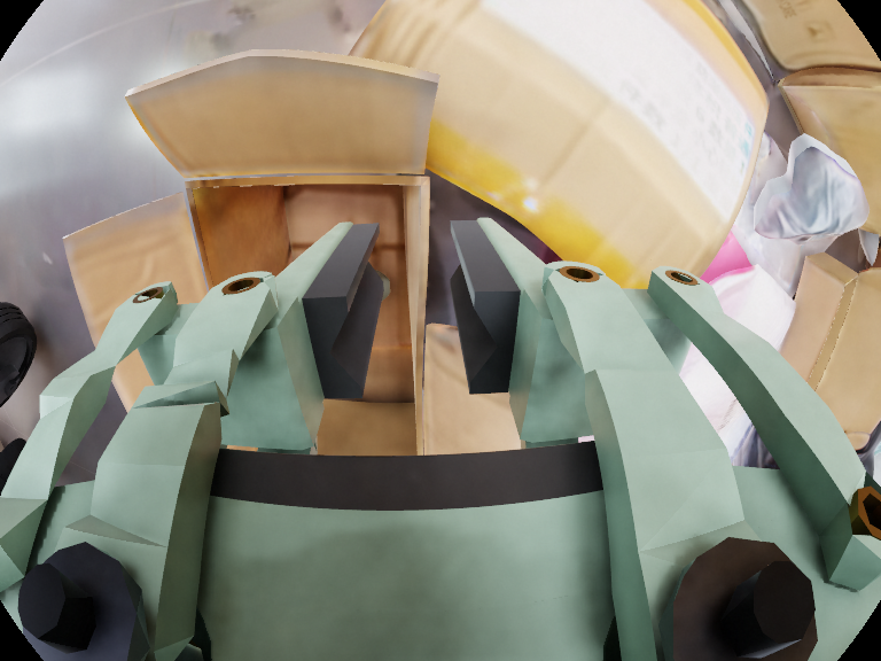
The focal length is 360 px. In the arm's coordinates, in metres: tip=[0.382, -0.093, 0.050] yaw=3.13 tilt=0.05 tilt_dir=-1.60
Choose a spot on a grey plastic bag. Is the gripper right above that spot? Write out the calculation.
Grey plastic bag: pixel (811, 215)
Where the gripper would land: (417, 233)
Offset right in the image ~ 0.278 m
Offset up in the image ~ 0.032 m
Image right, in the arm's axes = (cos(yaw), sin(yaw)) = (cos(3.13), sin(3.13)) = (-1.000, 0.012)
Image up, in the arm's axes = (-sin(yaw), cos(yaw)) = (-0.012, -1.000)
Move = offset right * image right + offset up * image up = 0.278 * (-1.000, 0.012) + 0.032 * (-0.012, -1.000) = (-0.278, -0.029) m
Target = tip + move = (0.382, -0.093) + (-0.278, -0.029) = (0.104, -0.122) m
Length of the move = sqrt((-0.278)**2 + (-0.029)**2) = 0.280 m
Lined up (within 0.02 m)? 0.280 >= 0.02, so no
